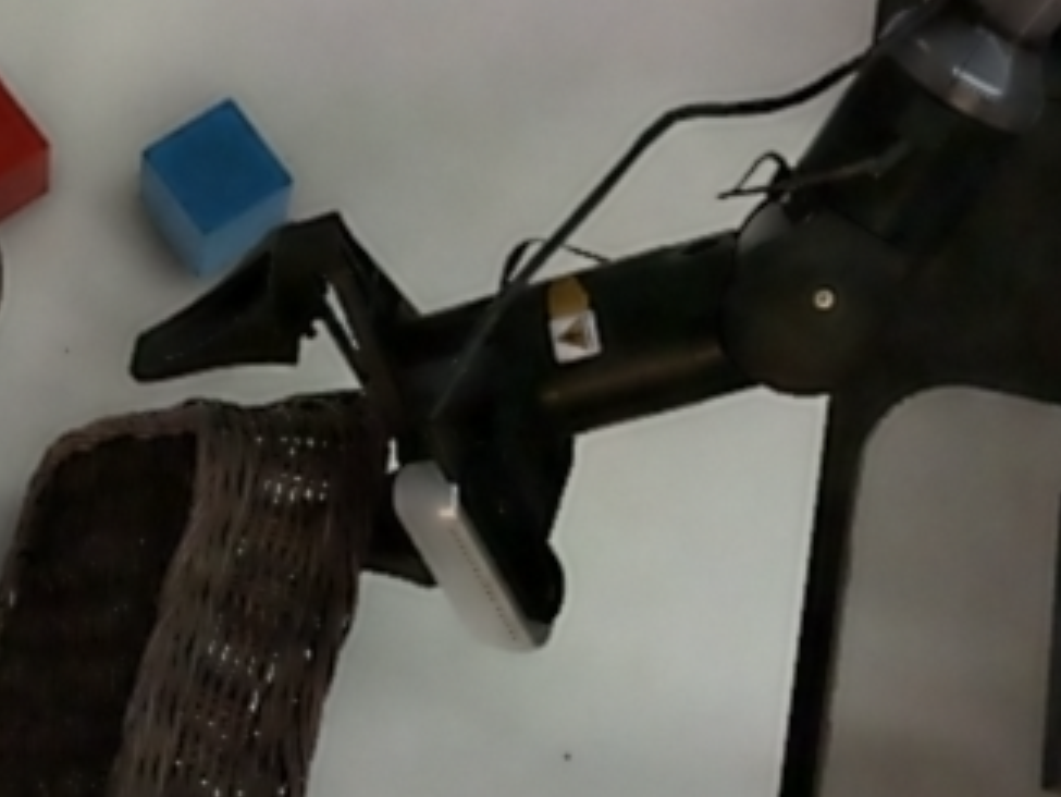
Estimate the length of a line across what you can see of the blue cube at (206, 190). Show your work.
Real size ~ 6.3 cm
Edge pixels: (160, 225), (267, 147)
Size in the image = sqrt((267 - 160)**2 + (225 - 147)**2) = 132 px
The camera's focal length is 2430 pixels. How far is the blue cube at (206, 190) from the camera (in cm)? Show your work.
Depth = focal length * real size / size in the image = 2430 * 6.3 / 132 = 116.0 cm
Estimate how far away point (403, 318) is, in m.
0.871
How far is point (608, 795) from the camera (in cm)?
106.7
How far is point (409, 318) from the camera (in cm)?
87.5
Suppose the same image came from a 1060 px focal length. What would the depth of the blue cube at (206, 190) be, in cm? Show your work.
Depth = focal length * real size / size in the image = 1060 * 6.3 / 132 = 50.6 cm
